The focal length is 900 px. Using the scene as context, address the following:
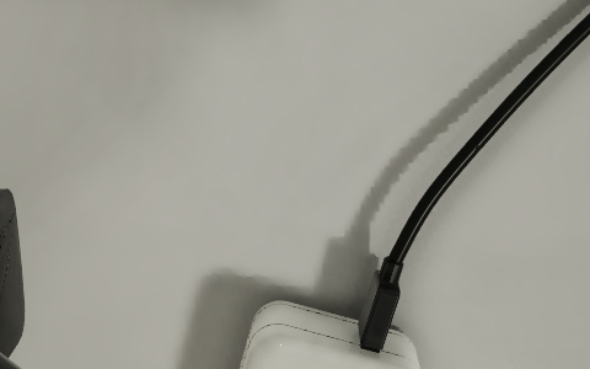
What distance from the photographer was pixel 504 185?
0.757 ft

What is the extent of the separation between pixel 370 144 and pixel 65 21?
0.082 meters

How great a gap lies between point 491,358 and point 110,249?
0.106 m

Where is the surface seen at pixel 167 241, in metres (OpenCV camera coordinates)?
(-0.033, 0.015, 0.237)

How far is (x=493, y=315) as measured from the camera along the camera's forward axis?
0.240 meters

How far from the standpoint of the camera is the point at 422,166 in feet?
0.754

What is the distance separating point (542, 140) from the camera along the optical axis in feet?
0.746

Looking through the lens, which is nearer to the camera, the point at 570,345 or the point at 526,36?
the point at 526,36

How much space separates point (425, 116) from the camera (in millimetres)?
226

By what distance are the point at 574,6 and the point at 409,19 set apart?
0.040 metres

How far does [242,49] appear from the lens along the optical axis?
0.223 metres

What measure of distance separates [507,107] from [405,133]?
0.088ft

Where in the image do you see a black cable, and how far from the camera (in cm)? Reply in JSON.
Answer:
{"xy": [428, 201], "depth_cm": 21.7}

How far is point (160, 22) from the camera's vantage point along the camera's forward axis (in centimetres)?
22.2

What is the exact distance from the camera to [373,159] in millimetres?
230

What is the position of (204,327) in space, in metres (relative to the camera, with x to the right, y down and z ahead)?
(-0.024, 0.039, 0.243)
